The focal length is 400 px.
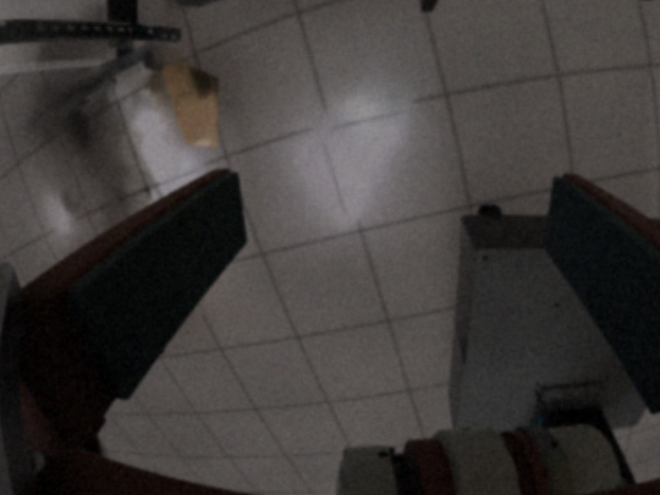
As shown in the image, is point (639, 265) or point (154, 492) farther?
point (639, 265)

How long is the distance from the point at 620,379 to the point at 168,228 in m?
1.05

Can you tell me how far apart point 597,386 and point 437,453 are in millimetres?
867

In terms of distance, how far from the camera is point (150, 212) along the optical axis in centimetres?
6.9

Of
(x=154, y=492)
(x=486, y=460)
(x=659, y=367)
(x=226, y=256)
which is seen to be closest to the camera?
(x=154, y=492)

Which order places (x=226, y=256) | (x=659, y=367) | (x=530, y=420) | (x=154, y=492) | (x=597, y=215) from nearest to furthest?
(x=154, y=492)
(x=659, y=367)
(x=597, y=215)
(x=226, y=256)
(x=530, y=420)

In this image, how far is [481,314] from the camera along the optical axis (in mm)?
732

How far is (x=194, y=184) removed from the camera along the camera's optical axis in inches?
3.37

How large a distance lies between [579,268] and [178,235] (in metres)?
0.08

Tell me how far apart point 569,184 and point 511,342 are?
0.77 m

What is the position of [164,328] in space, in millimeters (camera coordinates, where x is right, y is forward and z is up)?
(-30, 65, -14)

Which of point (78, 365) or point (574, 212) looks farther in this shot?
point (574, 212)

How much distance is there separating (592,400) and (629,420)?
21.1 centimetres

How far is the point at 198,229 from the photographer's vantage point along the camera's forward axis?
0.08 m

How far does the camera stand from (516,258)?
673 millimetres

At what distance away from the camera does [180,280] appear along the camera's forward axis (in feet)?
0.23

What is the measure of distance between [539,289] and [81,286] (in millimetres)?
783

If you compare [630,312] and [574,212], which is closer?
[630,312]

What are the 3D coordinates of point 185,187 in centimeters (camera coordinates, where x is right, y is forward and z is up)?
(-3.2, 8.3, 1.3)

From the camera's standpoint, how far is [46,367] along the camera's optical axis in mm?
40

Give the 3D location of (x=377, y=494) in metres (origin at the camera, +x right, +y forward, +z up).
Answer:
(0.016, 0.136, -0.098)

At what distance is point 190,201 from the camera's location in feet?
0.25

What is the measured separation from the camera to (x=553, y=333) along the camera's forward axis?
28.46 inches
